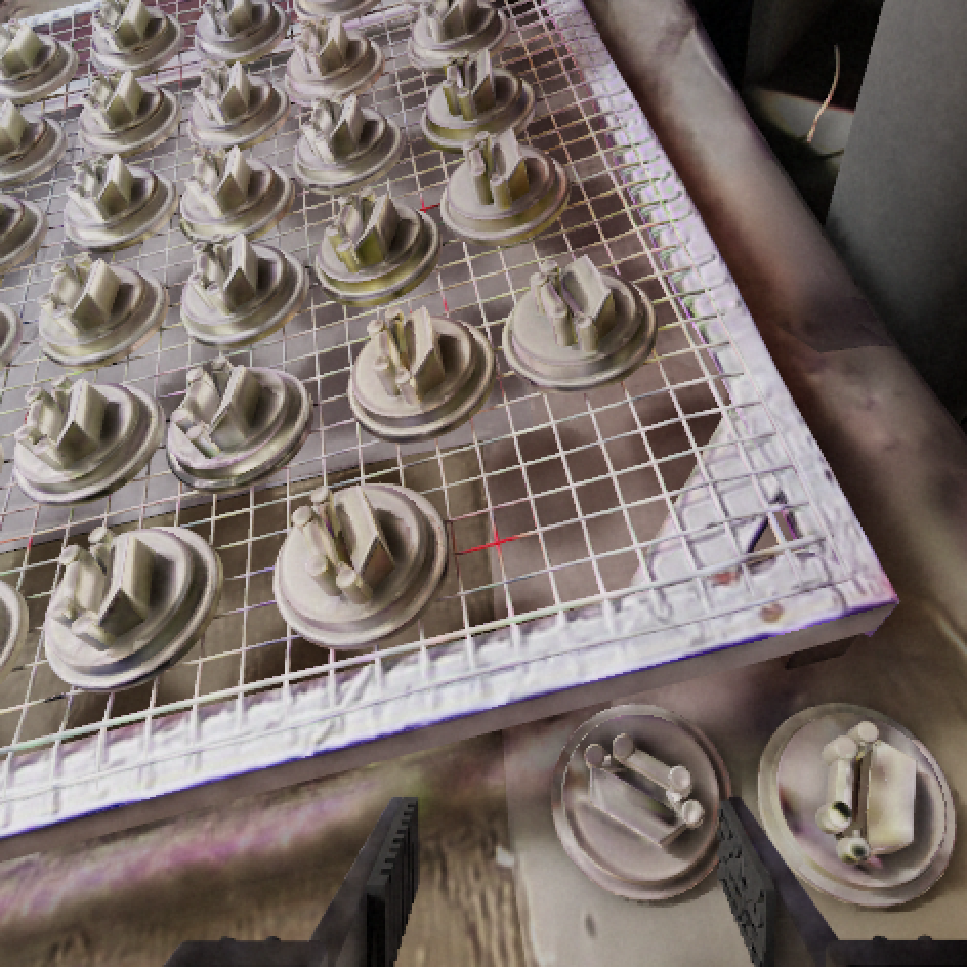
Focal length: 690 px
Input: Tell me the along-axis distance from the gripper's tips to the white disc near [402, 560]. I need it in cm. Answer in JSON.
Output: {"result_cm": 6}
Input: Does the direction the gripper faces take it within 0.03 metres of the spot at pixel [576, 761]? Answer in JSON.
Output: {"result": true}
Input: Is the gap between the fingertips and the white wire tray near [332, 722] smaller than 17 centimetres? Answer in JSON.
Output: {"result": true}
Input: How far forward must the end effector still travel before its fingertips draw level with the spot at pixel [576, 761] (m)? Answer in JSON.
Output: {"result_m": 0.07}
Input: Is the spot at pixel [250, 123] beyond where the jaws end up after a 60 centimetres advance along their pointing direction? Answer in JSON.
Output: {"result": false}
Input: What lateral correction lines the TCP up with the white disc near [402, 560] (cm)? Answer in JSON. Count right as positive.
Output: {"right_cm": -6}
